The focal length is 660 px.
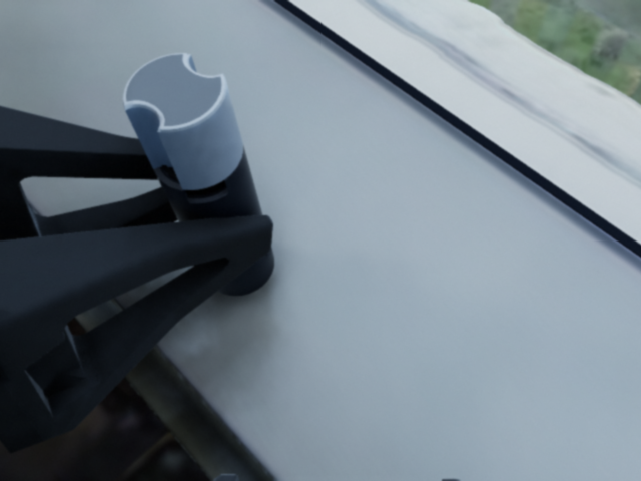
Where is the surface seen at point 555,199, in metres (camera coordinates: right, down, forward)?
(0.082, -0.014, 0.229)

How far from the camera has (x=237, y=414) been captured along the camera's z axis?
19.5cm

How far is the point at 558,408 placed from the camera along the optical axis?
0.628 feet

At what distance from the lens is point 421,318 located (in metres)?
0.208

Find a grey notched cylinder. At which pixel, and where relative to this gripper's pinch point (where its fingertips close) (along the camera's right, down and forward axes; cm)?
[162, 120], offset (-3.7, -6.9, 4.0)

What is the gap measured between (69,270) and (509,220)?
0.475 feet

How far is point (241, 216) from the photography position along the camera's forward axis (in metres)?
0.179

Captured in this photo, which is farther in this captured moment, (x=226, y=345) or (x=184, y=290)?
(x=226, y=345)

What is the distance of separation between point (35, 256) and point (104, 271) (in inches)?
0.57

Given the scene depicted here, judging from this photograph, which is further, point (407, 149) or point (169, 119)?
point (407, 149)

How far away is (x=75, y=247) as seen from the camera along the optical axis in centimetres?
14.9

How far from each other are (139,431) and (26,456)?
0.211 metres

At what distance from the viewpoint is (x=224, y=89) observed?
14.8 cm

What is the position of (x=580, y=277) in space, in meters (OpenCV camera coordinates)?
(0.085, 0.012, 0.213)

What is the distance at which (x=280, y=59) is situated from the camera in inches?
10.62

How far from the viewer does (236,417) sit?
0.195 meters

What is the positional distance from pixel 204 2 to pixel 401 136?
11.3 cm

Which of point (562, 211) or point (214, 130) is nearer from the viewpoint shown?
point (214, 130)
